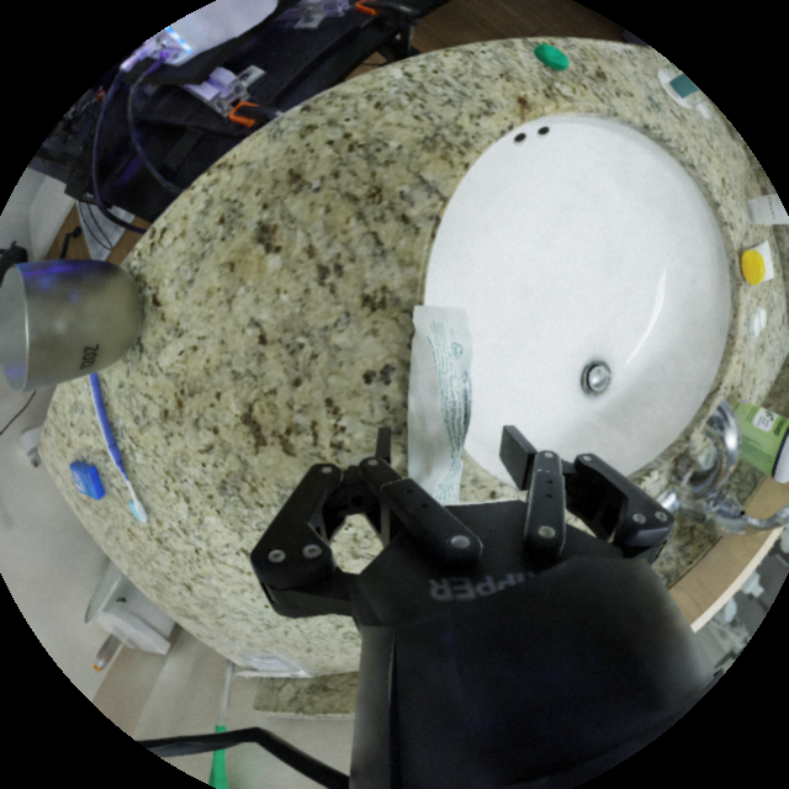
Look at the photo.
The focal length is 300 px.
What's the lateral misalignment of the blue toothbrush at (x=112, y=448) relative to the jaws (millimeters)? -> left: 298 mm
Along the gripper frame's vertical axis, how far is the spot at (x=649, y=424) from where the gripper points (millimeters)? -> down: 47 mm
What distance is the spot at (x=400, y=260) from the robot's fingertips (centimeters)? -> 10.9 cm
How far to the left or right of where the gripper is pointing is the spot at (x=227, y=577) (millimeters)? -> left: 209 mm
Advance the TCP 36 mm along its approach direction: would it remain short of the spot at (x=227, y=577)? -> nope
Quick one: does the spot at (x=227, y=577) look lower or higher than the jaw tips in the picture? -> lower
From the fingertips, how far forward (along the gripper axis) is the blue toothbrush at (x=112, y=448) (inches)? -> 0.4 in
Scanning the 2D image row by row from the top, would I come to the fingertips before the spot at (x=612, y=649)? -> yep
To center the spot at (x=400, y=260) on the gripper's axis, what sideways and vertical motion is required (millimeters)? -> left: 27 mm / up: 102 mm
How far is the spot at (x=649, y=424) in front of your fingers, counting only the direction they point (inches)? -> 4.1 in
